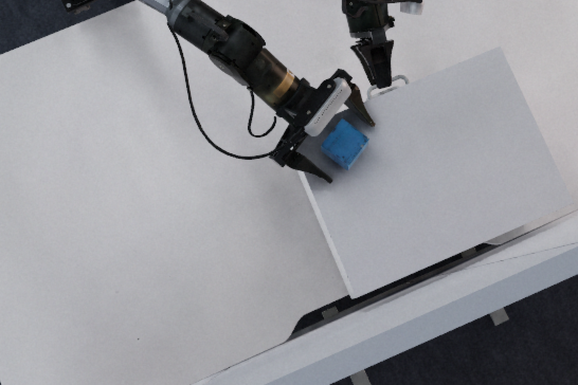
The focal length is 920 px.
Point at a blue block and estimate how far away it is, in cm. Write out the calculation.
Location: (340, 140)
Endpoints: (333, 159), (356, 129)
Size in the image = √((356 − 333)² + (159 − 129)²) = 38 px
True size ≈ 5.6 cm
Distance = focal length × true size / size in the image = 920 × 5.6 / 38 = 135.6 cm
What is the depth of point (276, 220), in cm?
168.8
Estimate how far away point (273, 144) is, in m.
1.714
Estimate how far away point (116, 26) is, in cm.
174.6
